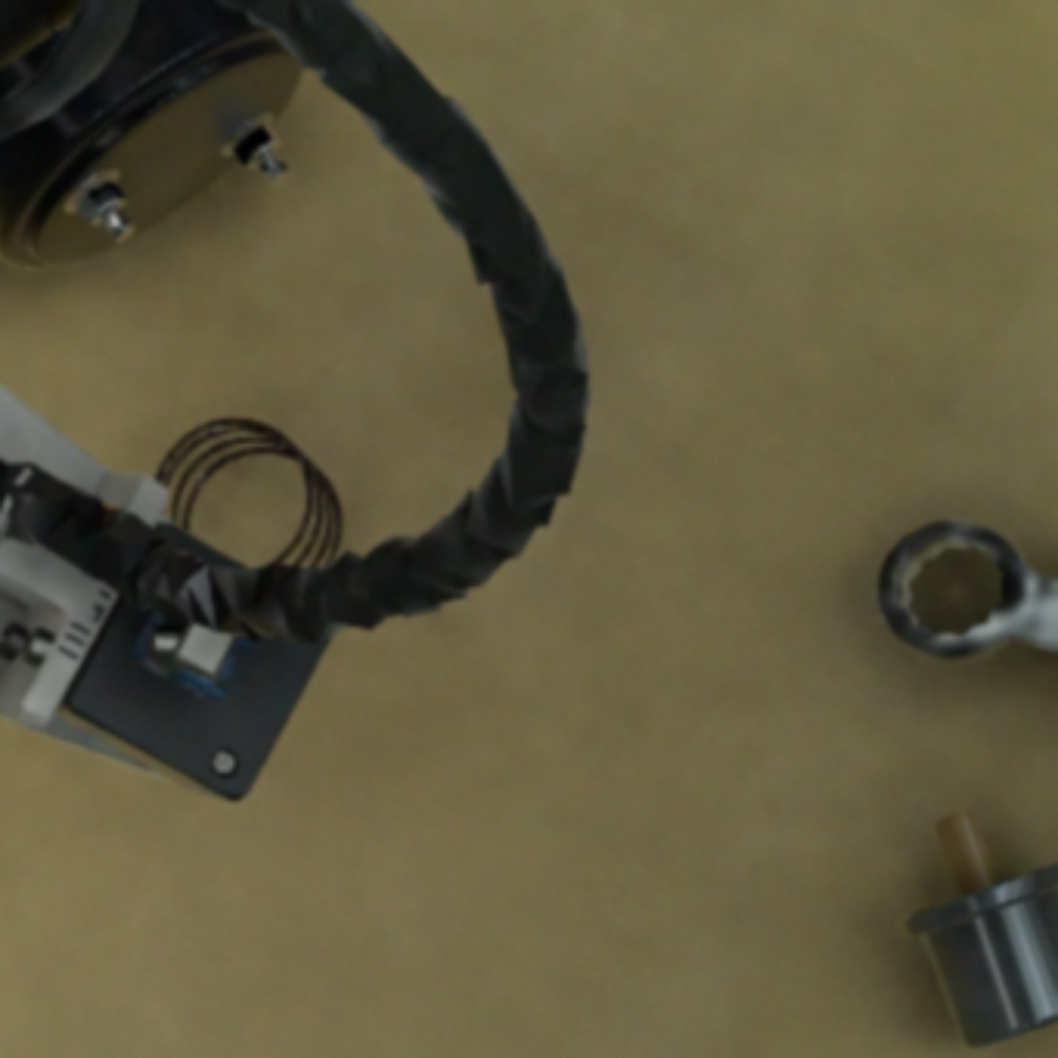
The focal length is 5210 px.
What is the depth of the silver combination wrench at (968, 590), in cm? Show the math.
Actual size ~ 2.3 cm
Opposite edges: (968, 521), (968, 660)
Size in the image = 660 - 521 = 139 px
Distance = focal length * actual size / size in the image = 5210 * 2.3 / 139 = 86.2 cm
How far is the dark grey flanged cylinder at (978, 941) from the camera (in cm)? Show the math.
Actual size ~ 3.5 cm
Opposite edges: (978, 829), (978, 1047)
Size in the image = 1047 - 829 = 218 px
Distance = focal length * actual size / size in the image = 5210 * 3.5 / 218 = 83.6 cm
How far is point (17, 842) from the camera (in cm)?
88.2
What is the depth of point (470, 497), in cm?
65.0
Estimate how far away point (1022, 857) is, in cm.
84.6
